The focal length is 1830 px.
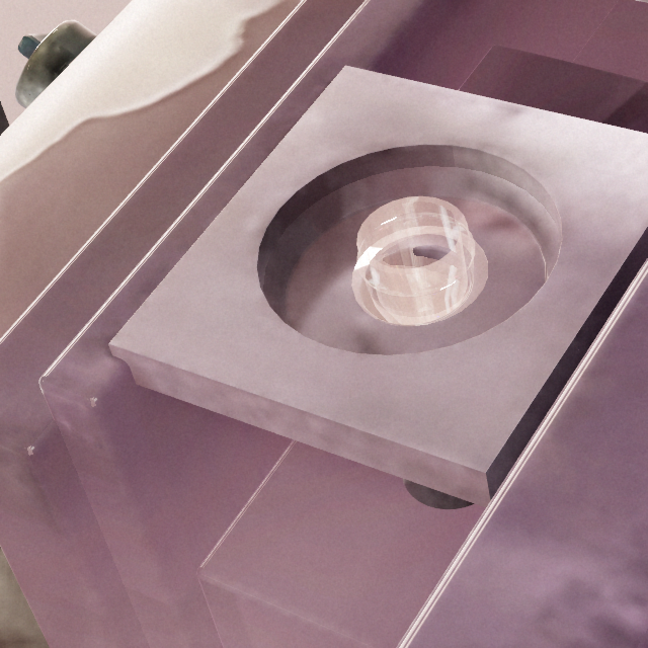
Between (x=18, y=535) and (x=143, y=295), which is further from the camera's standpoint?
(x=18, y=535)

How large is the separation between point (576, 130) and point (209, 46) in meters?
0.13

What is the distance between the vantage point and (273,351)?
39.3 centimetres

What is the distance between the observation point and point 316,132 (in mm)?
443

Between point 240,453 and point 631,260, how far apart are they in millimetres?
121

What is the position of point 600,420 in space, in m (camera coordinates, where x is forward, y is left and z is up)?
(0.363, -0.055, -0.019)

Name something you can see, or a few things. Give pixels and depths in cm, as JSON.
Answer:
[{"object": "clear preform", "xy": [437, 286], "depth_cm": 40.4}]

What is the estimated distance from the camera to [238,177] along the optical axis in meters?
0.44

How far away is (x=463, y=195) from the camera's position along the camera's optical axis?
43.5 centimetres

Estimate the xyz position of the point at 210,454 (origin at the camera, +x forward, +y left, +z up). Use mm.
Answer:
(450, 28, -32)

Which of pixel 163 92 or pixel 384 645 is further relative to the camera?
pixel 163 92

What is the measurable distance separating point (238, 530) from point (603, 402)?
0.433 ft

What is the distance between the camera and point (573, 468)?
0.36 meters

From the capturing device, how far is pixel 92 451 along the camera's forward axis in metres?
0.42

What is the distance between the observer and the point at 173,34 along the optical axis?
526mm

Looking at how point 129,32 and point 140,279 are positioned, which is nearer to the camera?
point 140,279

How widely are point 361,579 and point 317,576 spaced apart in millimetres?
11

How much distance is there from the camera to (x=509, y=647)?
331 millimetres
